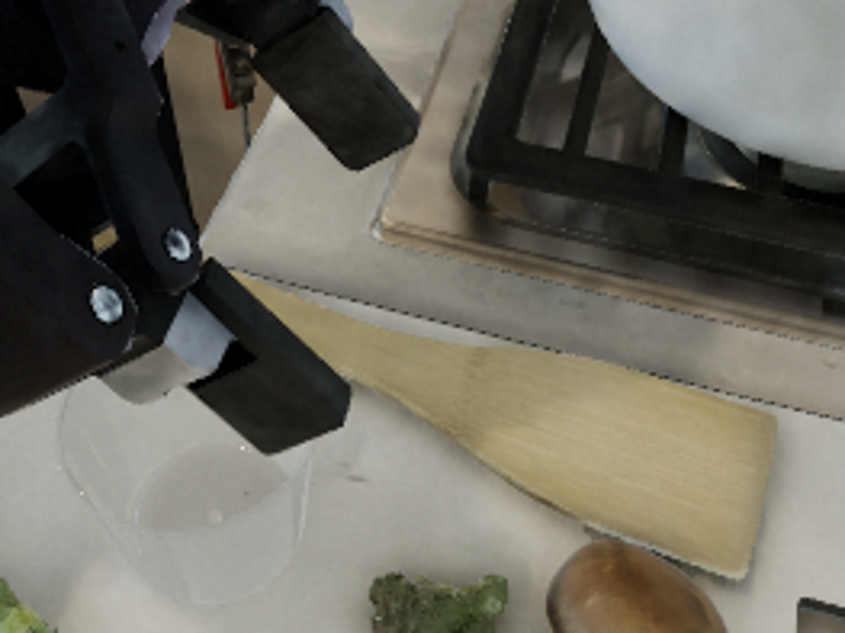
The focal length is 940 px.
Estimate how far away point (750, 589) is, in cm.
28.3
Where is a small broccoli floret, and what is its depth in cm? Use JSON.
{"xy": [467, 612], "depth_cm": 25.5}
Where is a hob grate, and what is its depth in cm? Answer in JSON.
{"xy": [573, 175], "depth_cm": 34.0}
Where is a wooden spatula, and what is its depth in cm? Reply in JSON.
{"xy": [644, 448], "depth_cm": 30.5}
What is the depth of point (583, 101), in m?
0.364
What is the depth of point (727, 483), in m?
0.296
